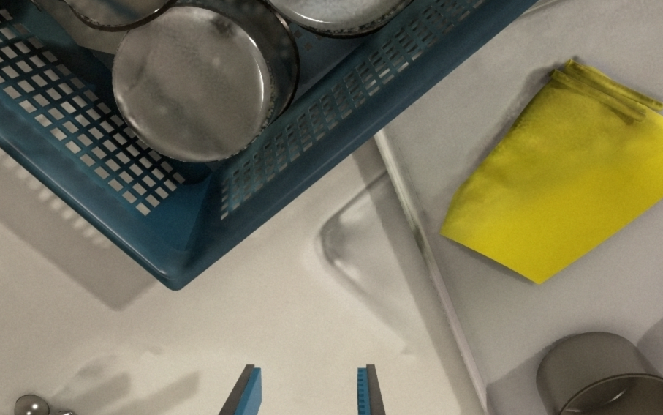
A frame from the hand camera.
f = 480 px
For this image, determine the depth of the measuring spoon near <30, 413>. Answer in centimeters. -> 38.5
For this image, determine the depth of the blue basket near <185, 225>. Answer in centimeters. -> 27.7
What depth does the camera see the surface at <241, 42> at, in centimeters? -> 22.8
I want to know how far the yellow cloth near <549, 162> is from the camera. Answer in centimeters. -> 29.2
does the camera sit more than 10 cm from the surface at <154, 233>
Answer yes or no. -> yes
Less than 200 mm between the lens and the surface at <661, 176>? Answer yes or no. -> no
